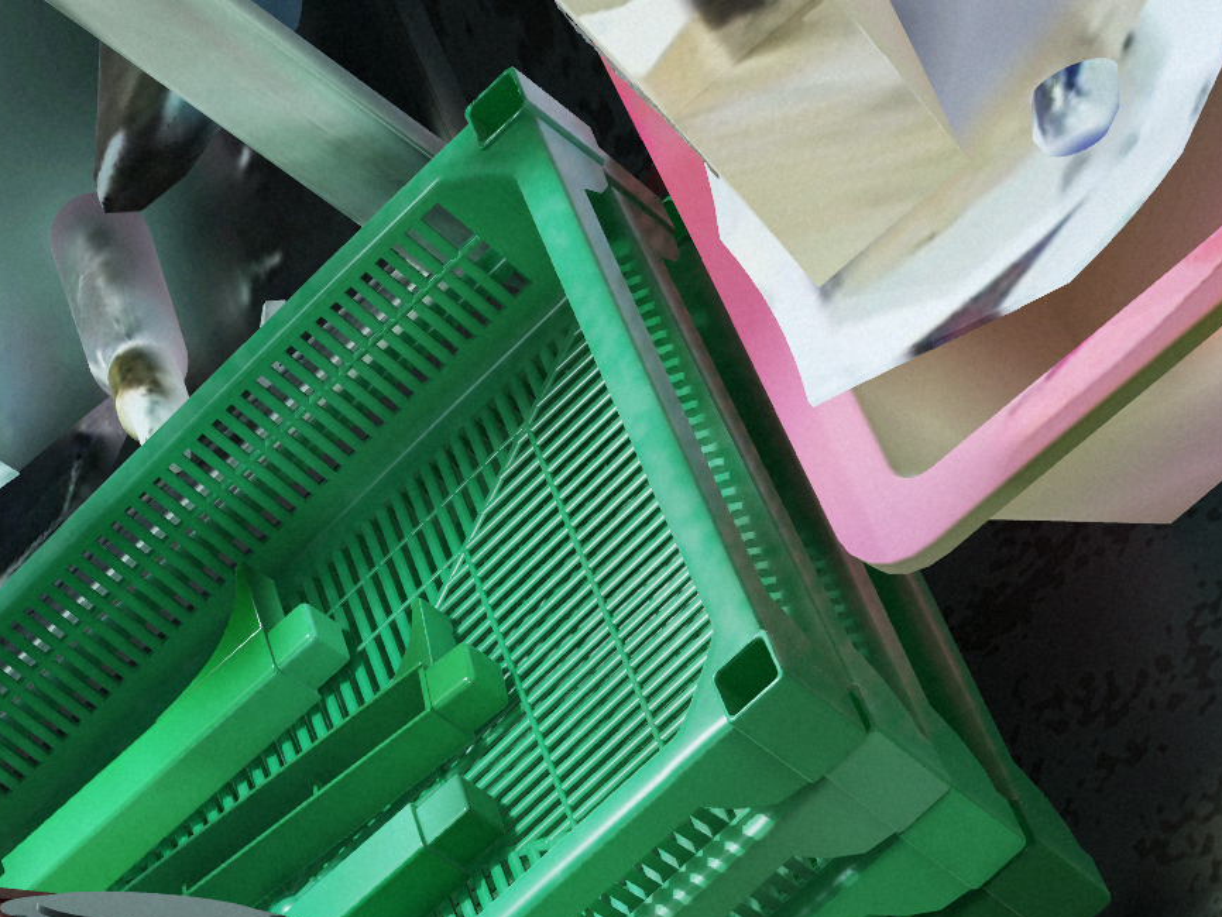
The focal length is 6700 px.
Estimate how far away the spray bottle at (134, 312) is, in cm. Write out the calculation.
True span ≈ 3.2 cm
Edges: (77, 331), (171, 300)
Span in pixels = √((171 − 77)² + (331 − 300)²) = 99 px
Depth = focal length × true span / span in pixels = 6700 × 3.2 / 99 = 216.6 cm
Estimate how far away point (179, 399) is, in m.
2.13
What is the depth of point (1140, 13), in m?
1.90
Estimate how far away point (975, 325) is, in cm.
190.1
